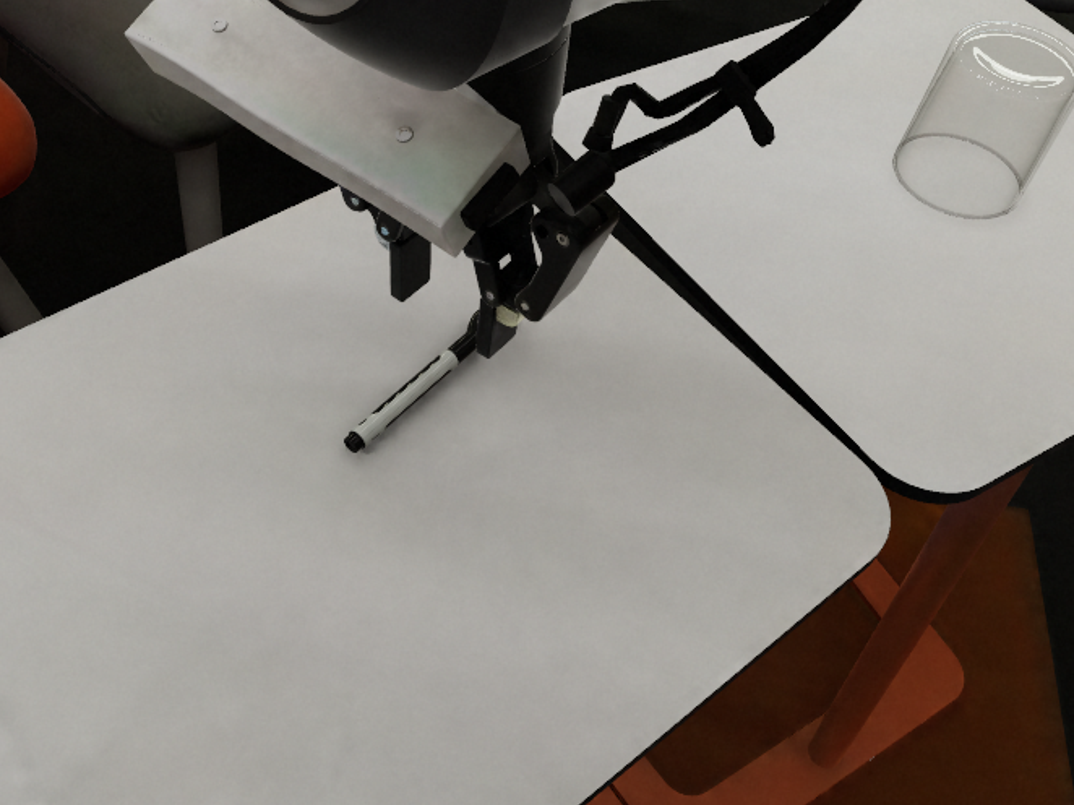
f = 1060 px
Any idea how wide the clear cup at pixel x=993, y=124 is?
[A] 30 inches
[B] 14 inches
[C] 3 inches
[D] 7 inches
=> C
Distance of the clear cup at pixel x=993, y=124 from the lens?
[A] 24 inches
[B] 11 inches
[C] 52 inches
=> A
